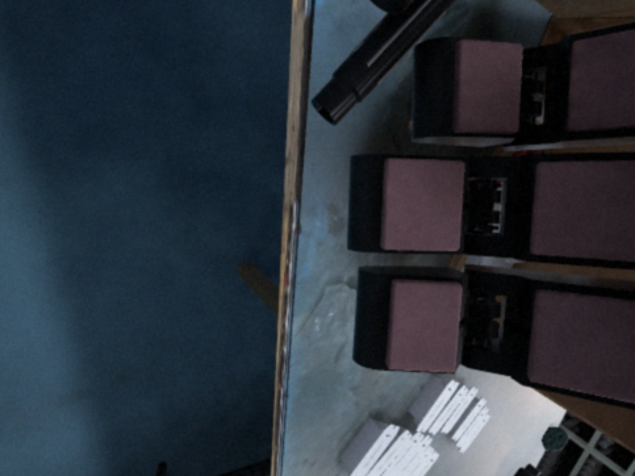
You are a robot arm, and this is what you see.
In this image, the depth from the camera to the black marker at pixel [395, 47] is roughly 9.9 centimetres.
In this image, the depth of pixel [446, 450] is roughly 73.9 centimetres.
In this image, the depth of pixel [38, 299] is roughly 89.5 centimetres.
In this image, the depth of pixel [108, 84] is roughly 80.1 centimetres.
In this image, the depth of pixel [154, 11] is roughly 79.6 centimetres.
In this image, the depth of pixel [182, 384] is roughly 127.2 centimetres.
